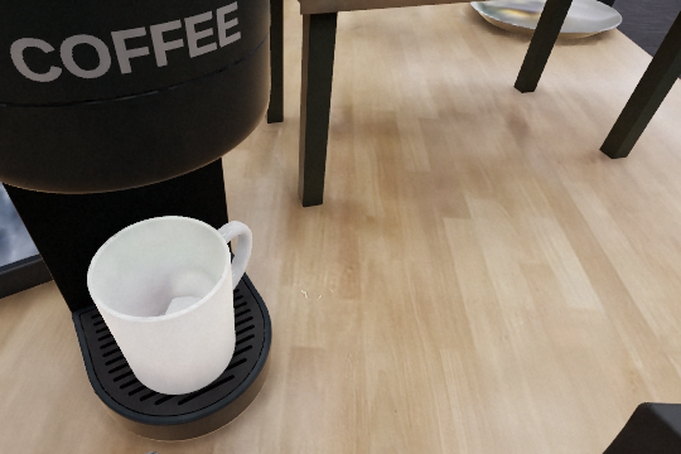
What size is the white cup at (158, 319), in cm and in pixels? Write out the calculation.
True span ≈ 9.9 cm
Edge pixels: (147, 386), (177, 216)
Span in the image = √((177 − 147)² + (386 − 216)²) = 173 px
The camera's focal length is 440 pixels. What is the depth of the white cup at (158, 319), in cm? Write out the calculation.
Depth = focal length × true span ÷ span in the image = 440 × 9.9 ÷ 173 = 25.2 cm
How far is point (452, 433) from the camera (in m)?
0.275
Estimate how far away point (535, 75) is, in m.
0.589
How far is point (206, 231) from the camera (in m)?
0.251
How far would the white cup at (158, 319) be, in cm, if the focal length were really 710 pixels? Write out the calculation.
Depth = focal length × true span ÷ span in the image = 710 × 9.9 ÷ 173 = 40.6 cm
